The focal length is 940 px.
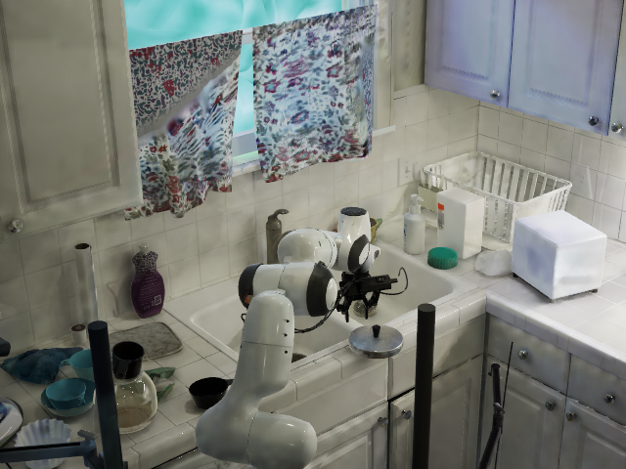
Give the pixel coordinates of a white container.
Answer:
(456,231)

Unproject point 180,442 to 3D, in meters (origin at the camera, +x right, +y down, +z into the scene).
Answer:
(-0.323, 0.507, 2.296)

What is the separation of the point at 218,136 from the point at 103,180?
0.555 m

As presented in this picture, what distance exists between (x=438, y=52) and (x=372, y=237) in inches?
26.75

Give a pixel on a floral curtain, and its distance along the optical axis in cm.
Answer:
(291,65), 289.7 cm

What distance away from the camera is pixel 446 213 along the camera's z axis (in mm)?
3140

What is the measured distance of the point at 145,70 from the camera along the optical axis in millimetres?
2571

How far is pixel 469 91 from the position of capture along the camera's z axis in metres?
3.177

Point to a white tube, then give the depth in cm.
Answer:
(86, 278), 264.8 cm

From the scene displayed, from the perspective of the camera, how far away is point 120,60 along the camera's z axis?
2.218m

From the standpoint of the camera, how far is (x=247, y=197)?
3000 mm

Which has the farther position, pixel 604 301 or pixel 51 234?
pixel 604 301

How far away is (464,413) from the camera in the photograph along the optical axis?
3.048 m

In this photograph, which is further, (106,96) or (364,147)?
(364,147)

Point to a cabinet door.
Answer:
(485, 49)

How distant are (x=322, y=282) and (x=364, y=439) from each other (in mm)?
932

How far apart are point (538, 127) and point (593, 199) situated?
1.075ft

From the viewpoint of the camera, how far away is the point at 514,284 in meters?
2.979

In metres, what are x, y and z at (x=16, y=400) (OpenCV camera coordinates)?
(-0.769, 0.430, 2.441)

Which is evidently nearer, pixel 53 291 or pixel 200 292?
pixel 53 291

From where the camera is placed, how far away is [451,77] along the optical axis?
322.3cm
